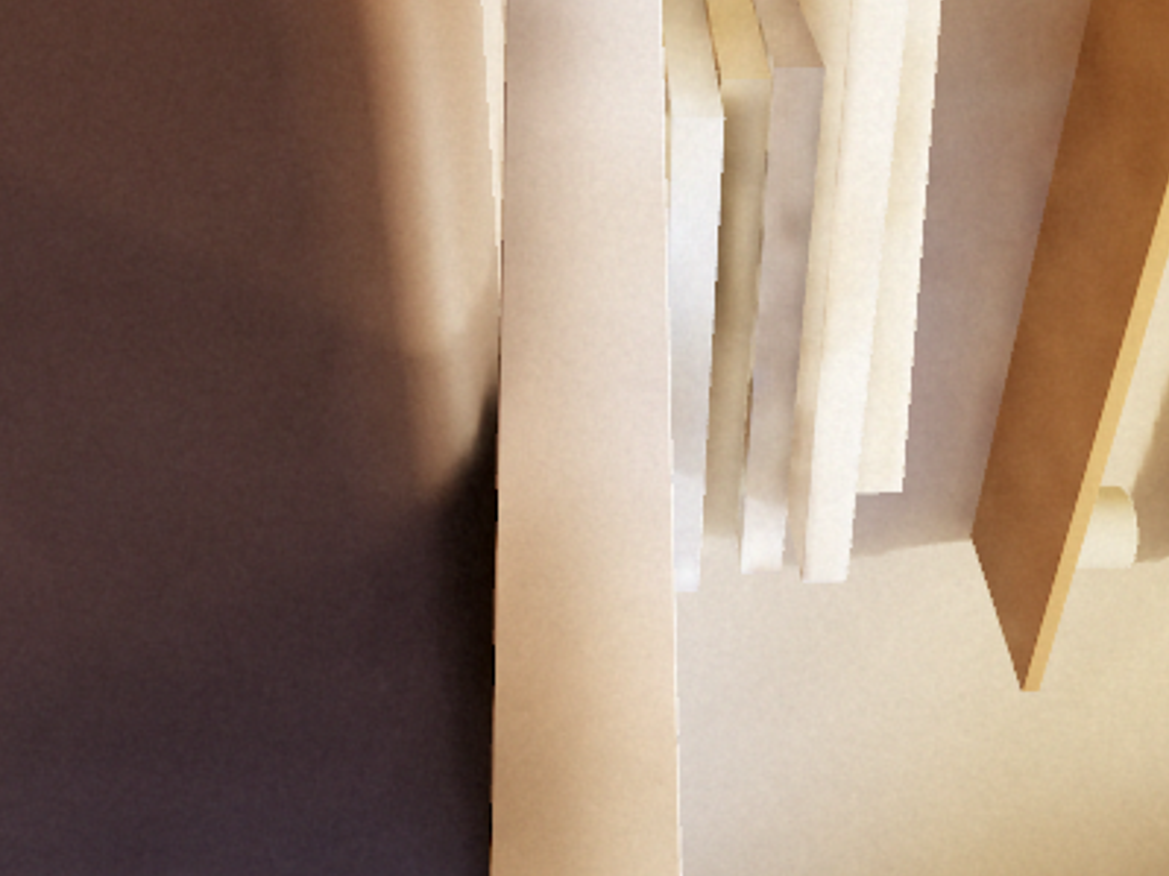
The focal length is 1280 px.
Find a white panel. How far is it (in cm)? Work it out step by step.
Location: (584, 604)
Edge pixels: (498, 363), (670, 363)
Apparent size = 670 - 498 = 172 px
True size ≈ 1.8 cm
Depth = focal length * true size / apparent size = 1280 * 1.8 / 172 = 13.4 cm
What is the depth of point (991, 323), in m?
1.560
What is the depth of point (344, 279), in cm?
11.8
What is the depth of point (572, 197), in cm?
14.1
